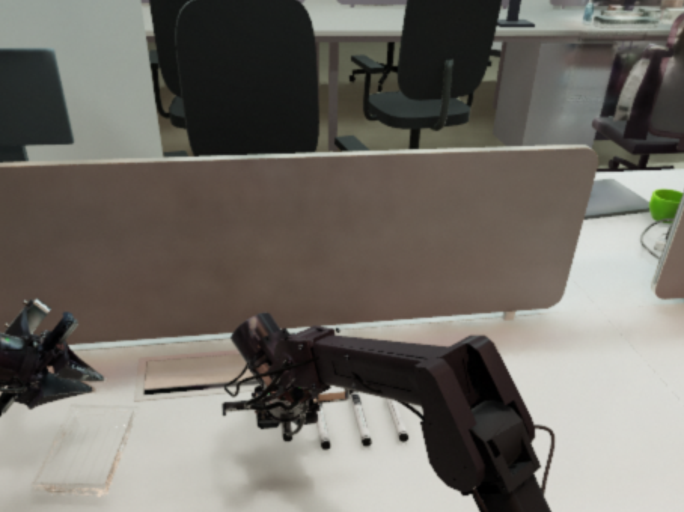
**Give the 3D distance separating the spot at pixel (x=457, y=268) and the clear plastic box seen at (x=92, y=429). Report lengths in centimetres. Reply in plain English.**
Straight-line distance, the spot at pixel (x=457, y=268) to the clear plastic box seen at (x=92, y=429): 67.3 centimeters.

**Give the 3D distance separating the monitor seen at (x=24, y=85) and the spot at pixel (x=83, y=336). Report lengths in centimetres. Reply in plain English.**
Straight-line distance, the monitor seen at (x=24, y=85) to the spot at pixel (x=83, y=336): 64.6 centimeters.

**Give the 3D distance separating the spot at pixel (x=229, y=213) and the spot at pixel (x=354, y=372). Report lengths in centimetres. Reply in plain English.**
Straight-line distance, the spot at pixel (x=229, y=213) to the spot at pixel (x=354, y=372): 49.7 centimeters.

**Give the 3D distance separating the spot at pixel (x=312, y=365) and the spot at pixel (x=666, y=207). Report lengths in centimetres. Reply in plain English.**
Straight-line distance, the spot at pixel (x=312, y=365) to the spot at pixel (x=666, y=207): 129.7 centimeters.

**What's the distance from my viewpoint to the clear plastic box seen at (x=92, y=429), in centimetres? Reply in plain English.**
From the lens, the clear plastic box seen at (x=92, y=429) is about 98.6 centimeters away.

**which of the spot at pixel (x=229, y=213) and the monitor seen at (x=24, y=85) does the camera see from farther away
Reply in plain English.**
For the spot at pixel (x=229, y=213) versus the monitor seen at (x=24, y=85), the deeper object is the monitor seen at (x=24, y=85).

